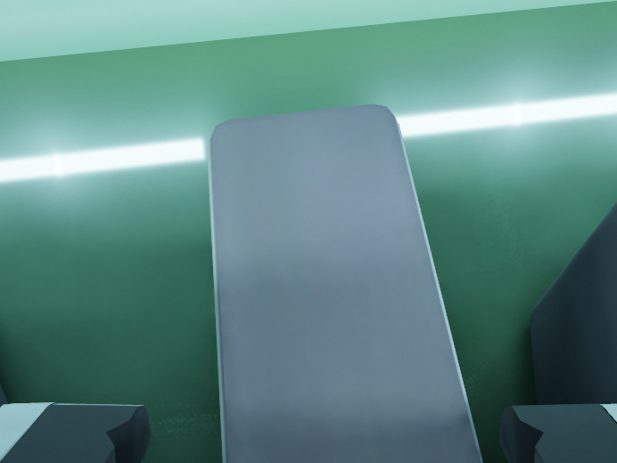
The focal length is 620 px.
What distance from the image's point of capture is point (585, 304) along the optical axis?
0.318ft

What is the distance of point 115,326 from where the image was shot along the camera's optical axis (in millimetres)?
133

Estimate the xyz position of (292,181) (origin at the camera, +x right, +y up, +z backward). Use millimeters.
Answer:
(-2, 7, -82)

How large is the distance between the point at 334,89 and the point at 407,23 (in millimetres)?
32

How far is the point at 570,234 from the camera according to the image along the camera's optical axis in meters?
0.140

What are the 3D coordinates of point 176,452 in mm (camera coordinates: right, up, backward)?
(-25, -42, -120)

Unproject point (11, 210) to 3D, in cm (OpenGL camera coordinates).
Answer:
(-6.9, 0.5, -14.7)

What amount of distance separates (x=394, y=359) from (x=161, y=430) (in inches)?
2.71

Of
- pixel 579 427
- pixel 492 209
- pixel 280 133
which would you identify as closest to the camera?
pixel 579 427

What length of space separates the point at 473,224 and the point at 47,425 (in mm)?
103

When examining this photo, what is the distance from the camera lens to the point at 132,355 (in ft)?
0.425

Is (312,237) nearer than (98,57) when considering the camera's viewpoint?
Yes

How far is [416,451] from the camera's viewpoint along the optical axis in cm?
6.6

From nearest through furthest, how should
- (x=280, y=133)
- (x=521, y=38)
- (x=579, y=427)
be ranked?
(x=579, y=427) < (x=280, y=133) < (x=521, y=38)

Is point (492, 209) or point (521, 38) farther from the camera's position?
point (521, 38)

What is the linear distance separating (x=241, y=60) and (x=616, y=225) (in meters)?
0.111

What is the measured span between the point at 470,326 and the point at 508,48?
0.268ft

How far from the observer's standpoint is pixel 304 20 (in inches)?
6.97

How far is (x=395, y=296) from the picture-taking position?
0.074 meters

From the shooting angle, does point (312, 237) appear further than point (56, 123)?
No

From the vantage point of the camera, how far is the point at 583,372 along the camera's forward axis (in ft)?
0.316

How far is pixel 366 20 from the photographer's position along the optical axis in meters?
0.176

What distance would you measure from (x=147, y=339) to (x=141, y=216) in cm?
3.0
